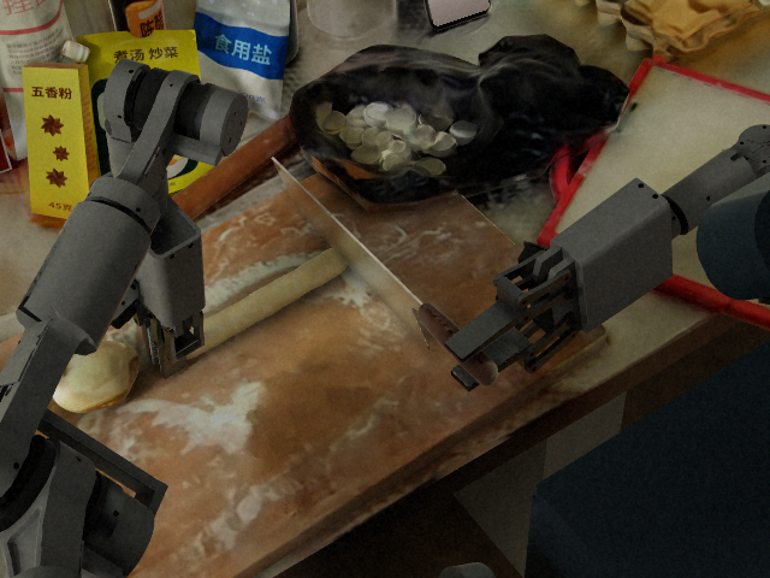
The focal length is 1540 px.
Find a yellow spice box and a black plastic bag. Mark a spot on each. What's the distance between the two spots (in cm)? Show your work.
Yellow spice box: at (55, 90), depth ≈ 145.0 cm
Black plastic bag: at (525, 127), depth ≈ 147.2 cm
Gap in the image plane ≈ 44.6 cm
Depth gap = 147.2 - 145.0 = 2.2 cm
Straight-line distance = √(gap in the image plane² + depth gap²) = √(44.6² + 2.2²) = 44.7 cm
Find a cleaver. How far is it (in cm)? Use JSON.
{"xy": [319, 219], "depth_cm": 140.4}
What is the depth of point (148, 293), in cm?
122.0
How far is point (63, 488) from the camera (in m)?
0.939
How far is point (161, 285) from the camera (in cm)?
118.7
